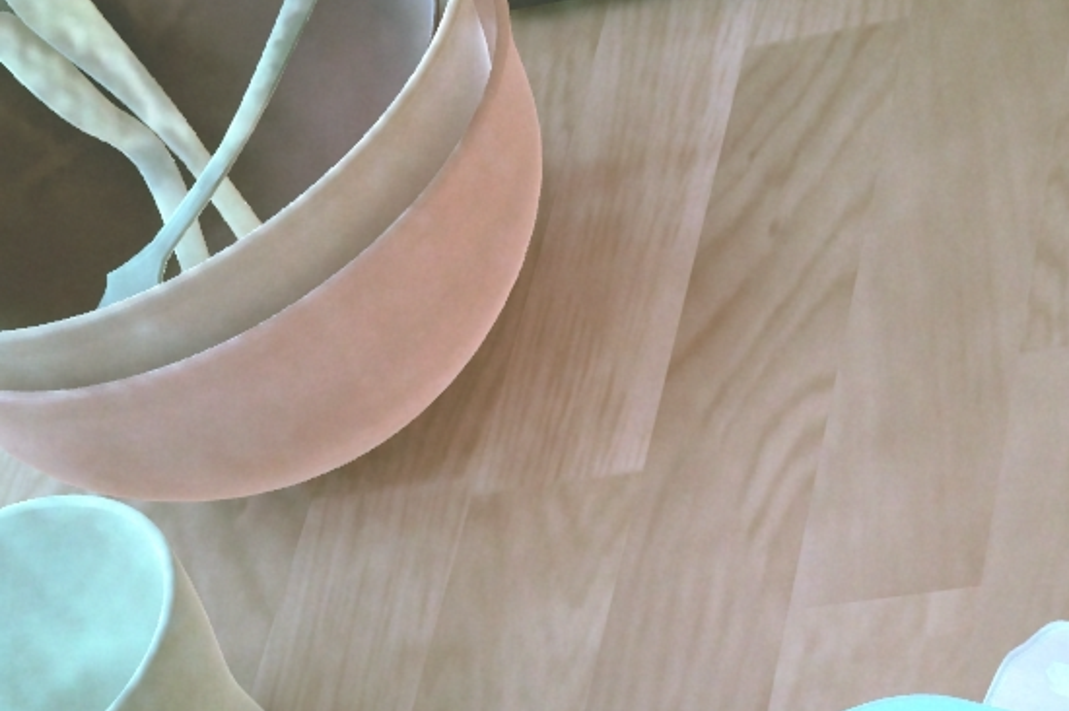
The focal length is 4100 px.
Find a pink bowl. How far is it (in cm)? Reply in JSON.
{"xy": [271, 385], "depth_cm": 103.4}
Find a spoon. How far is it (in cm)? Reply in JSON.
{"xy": [158, 168], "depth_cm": 113.9}
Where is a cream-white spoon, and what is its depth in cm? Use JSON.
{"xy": [57, 16], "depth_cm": 114.5}
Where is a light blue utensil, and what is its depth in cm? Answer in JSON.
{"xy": [154, 261], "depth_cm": 110.4}
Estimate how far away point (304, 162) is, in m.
1.157
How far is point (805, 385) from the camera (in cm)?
106.5
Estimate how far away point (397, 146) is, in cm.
102.7
